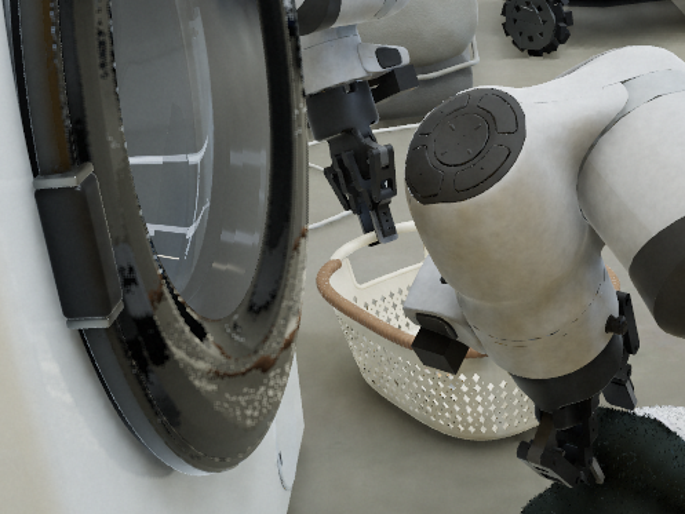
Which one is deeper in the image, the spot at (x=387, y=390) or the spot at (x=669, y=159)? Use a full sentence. When the spot at (x=669, y=159) and the spot at (x=387, y=390) are compared by camera distance, the farther is the spot at (x=387, y=390).
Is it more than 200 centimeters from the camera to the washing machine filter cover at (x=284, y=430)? no
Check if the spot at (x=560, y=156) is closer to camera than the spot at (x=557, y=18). yes
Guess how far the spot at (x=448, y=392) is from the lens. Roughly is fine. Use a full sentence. The range from the camera to the spot at (x=448, y=392) is 106 centimeters.
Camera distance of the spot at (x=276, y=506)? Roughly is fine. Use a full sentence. Relative to the camera, the spot at (x=276, y=506) sits at a depth of 95 centimeters.
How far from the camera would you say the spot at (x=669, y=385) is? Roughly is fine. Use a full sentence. Along the camera's viewing axis, the spot at (x=669, y=385) is 115 centimeters out.
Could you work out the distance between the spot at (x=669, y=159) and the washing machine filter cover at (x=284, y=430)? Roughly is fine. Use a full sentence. The Euclidean distance from the spot at (x=669, y=159) to the washing machine filter cover at (x=284, y=430) measures 51 centimeters.
